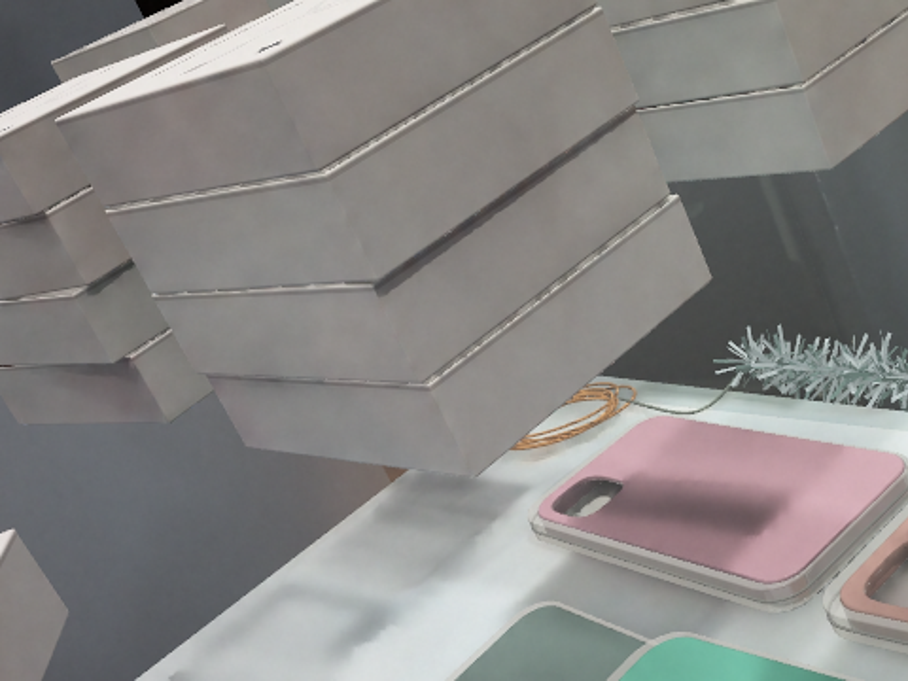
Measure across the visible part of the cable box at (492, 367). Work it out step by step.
Physical size ≈ 9.1 cm
Edges: (276, 451), (705, 285)
Apparent size = √((705 − 276)² + (451 − 285)²) = 460 px
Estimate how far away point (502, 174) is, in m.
0.231
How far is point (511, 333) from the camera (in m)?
0.234
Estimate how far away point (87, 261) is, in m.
0.310
